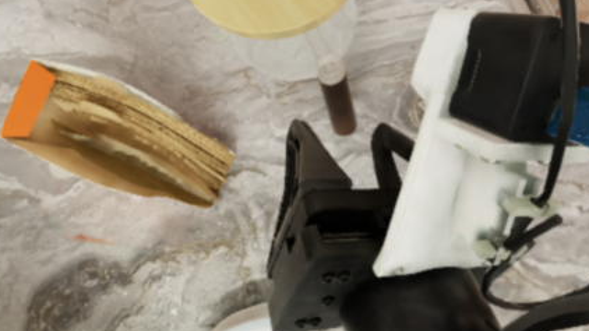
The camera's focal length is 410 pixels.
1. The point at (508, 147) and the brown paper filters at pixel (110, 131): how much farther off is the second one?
20 cm
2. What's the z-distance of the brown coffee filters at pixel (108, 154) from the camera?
34 cm
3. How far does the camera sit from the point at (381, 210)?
15 cm
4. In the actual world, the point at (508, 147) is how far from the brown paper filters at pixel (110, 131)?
27 cm
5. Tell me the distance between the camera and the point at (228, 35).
37 cm
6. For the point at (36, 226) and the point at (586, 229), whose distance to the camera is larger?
The point at (36, 226)
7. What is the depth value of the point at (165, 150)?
30 cm
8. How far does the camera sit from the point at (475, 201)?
12 cm
